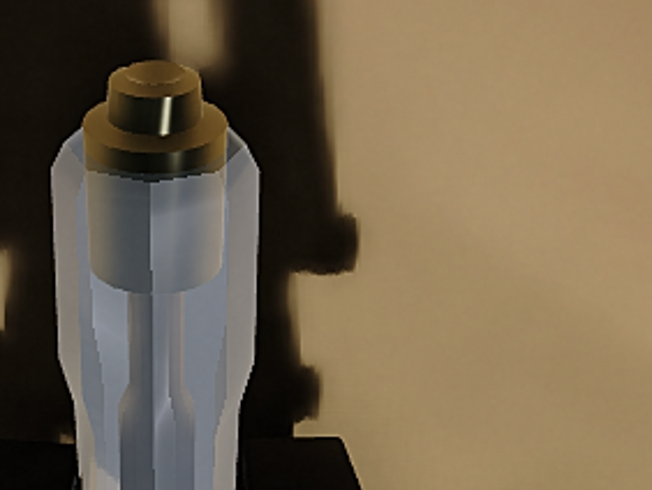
is the clear handled screwdriver near <130, 299> closer than 6 cm to the camera
(Y/N)
N

is the spot at <574, 86> closer than 9 cm to the camera
(Y/N)
N

is the spot at <405, 345> closer than 7 cm to the camera
(Y/N)
N

